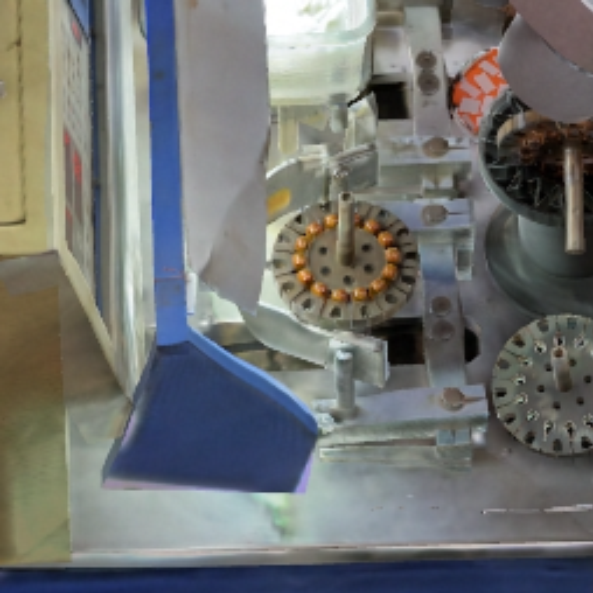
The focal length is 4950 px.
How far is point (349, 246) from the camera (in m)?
3.95
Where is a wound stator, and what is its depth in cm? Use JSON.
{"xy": [388, 271], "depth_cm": 396.1}
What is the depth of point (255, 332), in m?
3.95
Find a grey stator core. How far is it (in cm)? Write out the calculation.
Pixel: (563, 377)
Opposite edges: (564, 315), (564, 457)
Apparent span = 457 − 315 = 142 px
Physical span ≈ 12.0 cm
Depth = focal length × physical span / apparent span = 4950 × 12.0 / 142 = 418.3 cm
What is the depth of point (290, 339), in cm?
392.9
